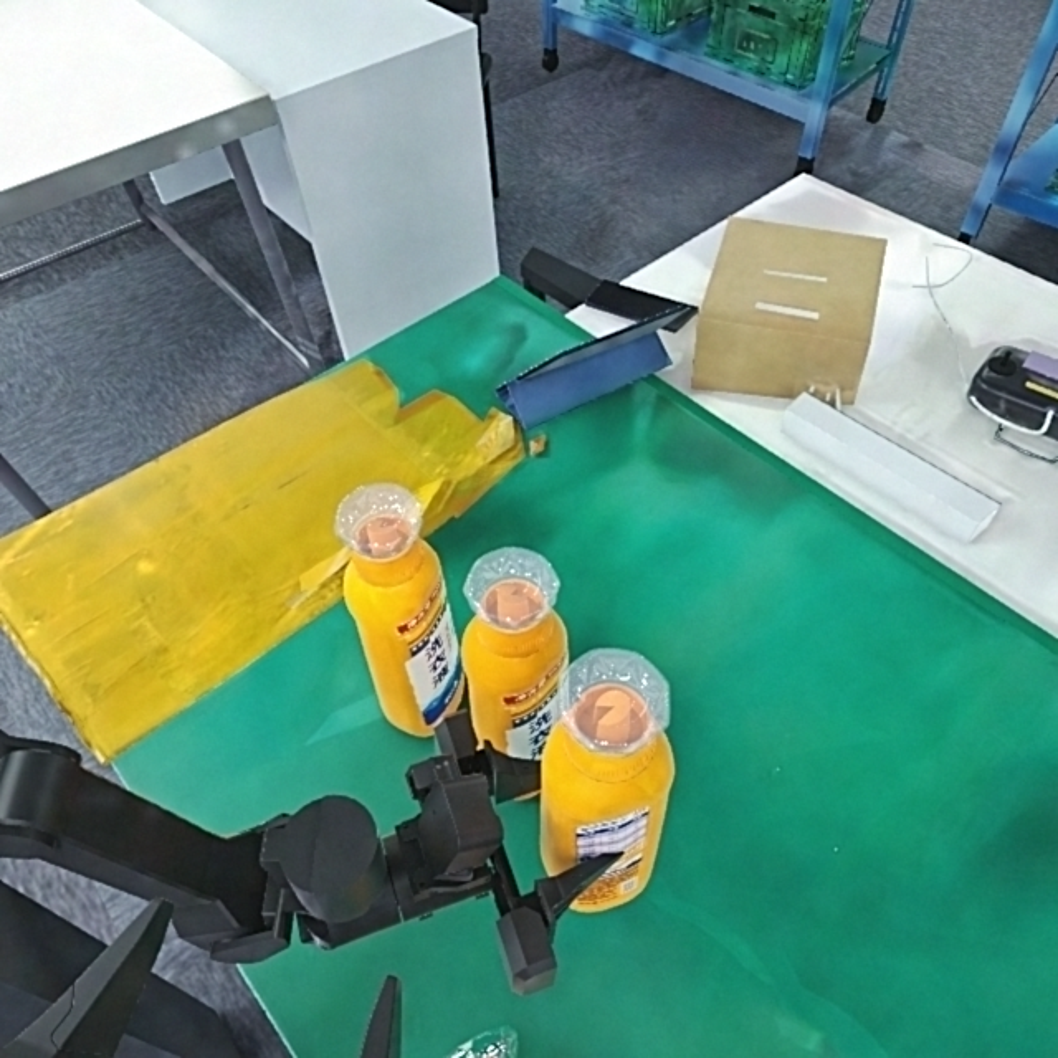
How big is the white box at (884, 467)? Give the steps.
True size ~ 26.8 cm
Edge pixels: (785, 410), (986, 526)
Size in the image = sqrt((986 - 785)**2 + (526 - 410)**2) = 232 px
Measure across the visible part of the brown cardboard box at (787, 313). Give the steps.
True size ~ 21.3 cm
Edge pixels: (702, 301), (874, 326)
Size in the image = sqrt((874 - 702)**2 + (326 - 301)**2) = 174 px
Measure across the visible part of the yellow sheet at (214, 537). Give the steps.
True size ~ 51.7 cm
Edge pixels: (31, 667), (398, 409)
Size in the image = sqrt((398 - 31)**2 + (667 - 409)**2) = 449 px
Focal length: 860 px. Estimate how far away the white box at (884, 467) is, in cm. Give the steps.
Distance from the camera = focal length * true size / size in the image = 860 * 26.8 / 232 = 99.3 cm
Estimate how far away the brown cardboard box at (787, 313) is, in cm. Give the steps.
Distance from the camera = focal length * true size / size in the image = 860 * 21.3 / 174 = 105.3 cm
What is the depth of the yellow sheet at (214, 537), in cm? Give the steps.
Distance from the camera = focal length * true size / size in the image = 860 * 51.7 / 449 = 99.0 cm
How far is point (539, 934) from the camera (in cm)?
53.6
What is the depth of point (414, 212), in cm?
208.3
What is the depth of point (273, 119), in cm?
165.9
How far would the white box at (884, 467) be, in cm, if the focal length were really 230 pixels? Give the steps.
Distance from the camera = focal length * true size / size in the image = 230 * 26.8 / 232 = 26.6 cm
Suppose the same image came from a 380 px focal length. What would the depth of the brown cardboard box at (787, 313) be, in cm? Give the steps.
Distance from the camera = focal length * true size / size in the image = 380 * 21.3 / 174 = 46.5 cm
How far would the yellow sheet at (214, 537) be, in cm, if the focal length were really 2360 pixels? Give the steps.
Distance from the camera = focal length * true size / size in the image = 2360 * 51.7 / 449 = 271.7 cm
